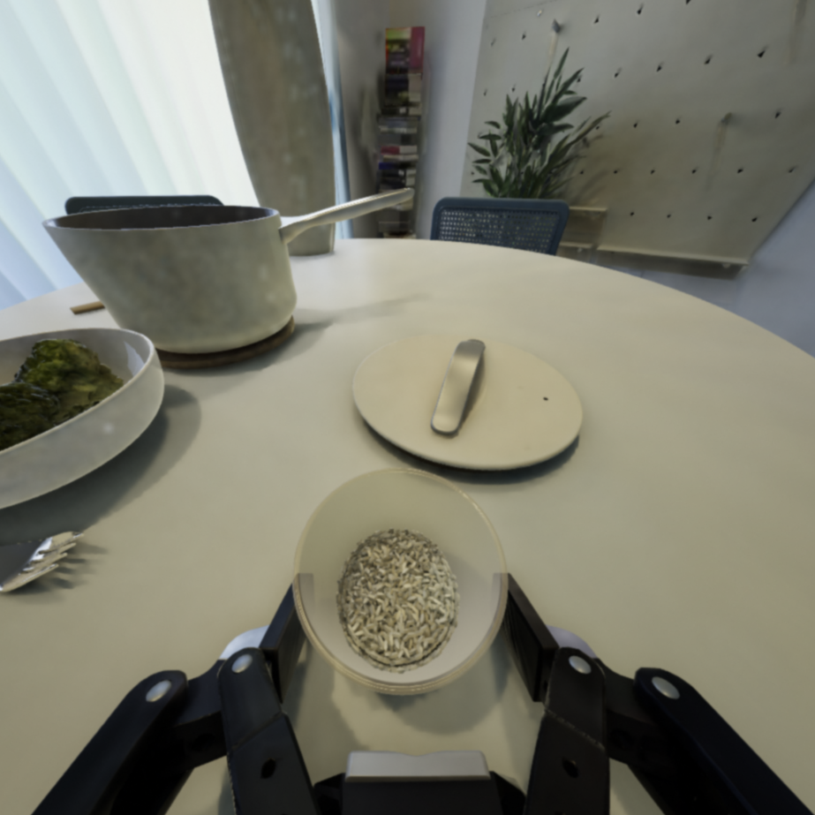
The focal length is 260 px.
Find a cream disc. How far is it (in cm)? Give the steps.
Position in the image: (487, 432)
Edges: (352, 387), (582, 420)
Span in pixels = √((582 - 352)² + (420 - 387)²) = 232 px
Actual span ≈ 18.9 cm
Depth = focal length · actual span / span in pixels = 260 · 18.9 / 232 = 21.2 cm
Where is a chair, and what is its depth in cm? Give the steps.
Position in the image: (561, 210)
Edges: (432, 211), (564, 228)
Span in pixels = √((564 - 432)² + (228 - 211)²) = 133 px
Actual span ≈ 45.9 cm
Depth = focal length · actual span / span in pixels = 260 · 45.9 / 133 = 89.7 cm
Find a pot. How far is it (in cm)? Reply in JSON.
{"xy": [191, 290], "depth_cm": 23.2}
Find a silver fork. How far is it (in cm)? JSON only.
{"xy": [12, 558], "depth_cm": 14.5}
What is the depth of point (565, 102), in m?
1.10
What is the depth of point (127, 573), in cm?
14.2
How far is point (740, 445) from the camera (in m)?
0.21
